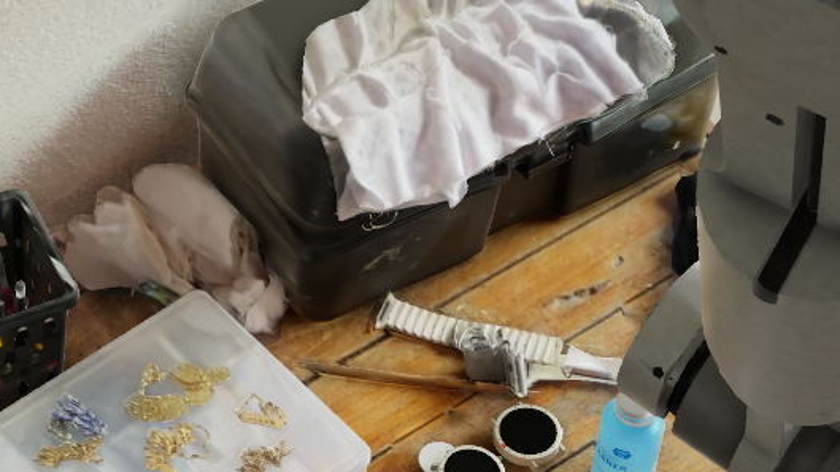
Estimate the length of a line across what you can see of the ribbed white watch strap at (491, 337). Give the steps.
Physical size ≈ 12.9 cm
Opposite edges: (379, 310), (558, 354)
Size in the image = √((558 - 379)² + (354 - 310)²) = 184 px
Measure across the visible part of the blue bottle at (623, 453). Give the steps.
Physical size ≈ 4.1 cm
Opposite edges: (595, 447), (657, 461)
Size in the image = √((657 - 595)² + (461 - 447)²) = 64 px
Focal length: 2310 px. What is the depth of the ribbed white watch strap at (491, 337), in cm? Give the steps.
Distance from the camera = focal length · physical size / size in the image = 2310 · 12.9 / 184 = 162.0 cm
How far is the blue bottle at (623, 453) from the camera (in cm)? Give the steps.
Distance from the camera = focal length · physical size / size in the image = 2310 · 4.1 / 64 = 148.0 cm
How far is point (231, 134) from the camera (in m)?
1.571
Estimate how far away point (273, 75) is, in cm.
153.3
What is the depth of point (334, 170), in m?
1.492
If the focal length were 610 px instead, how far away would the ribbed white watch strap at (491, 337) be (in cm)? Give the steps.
Distance from the camera = focal length · physical size / size in the image = 610 · 12.9 / 184 = 42.8 cm
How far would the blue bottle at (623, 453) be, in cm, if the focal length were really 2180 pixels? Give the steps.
Distance from the camera = focal length · physical size / size in the image = 2180 · 4.1 / 64 = 139.7 cm
